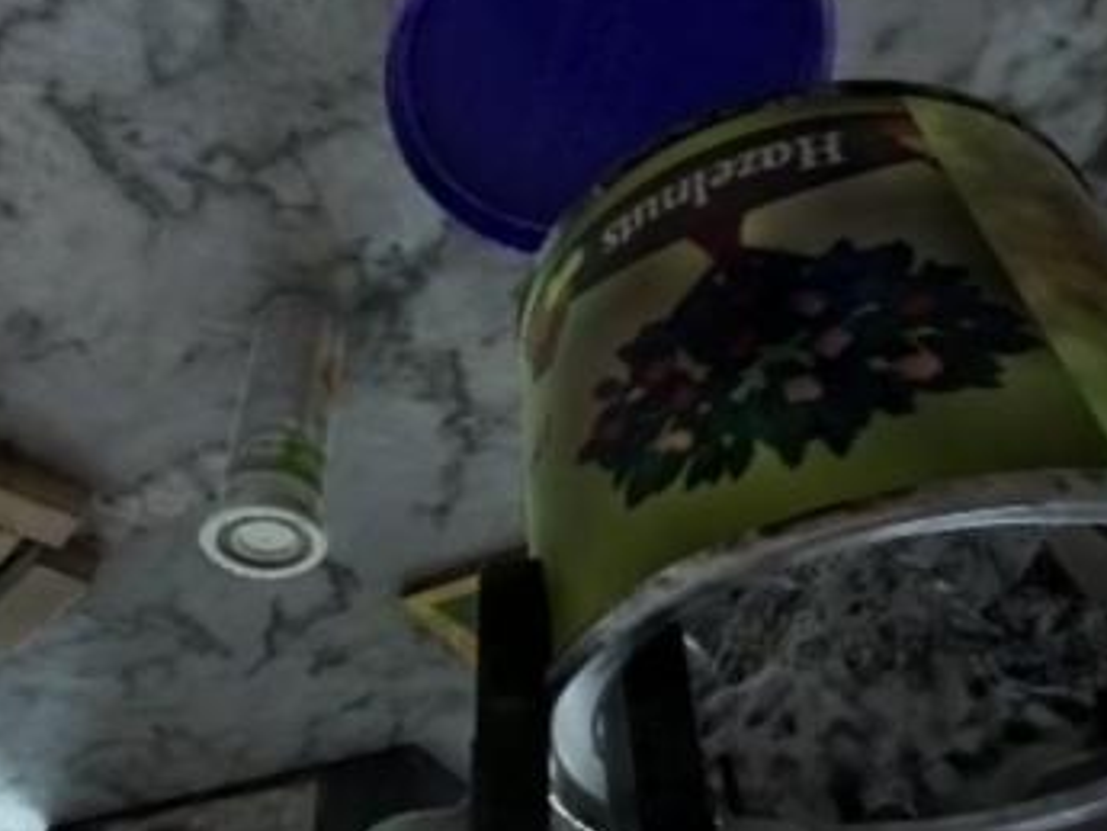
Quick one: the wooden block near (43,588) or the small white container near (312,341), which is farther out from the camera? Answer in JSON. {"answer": "wooden block"}
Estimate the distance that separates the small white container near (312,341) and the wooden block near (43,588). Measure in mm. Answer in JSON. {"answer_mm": 196}
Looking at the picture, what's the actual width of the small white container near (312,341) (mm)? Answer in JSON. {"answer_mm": 27}
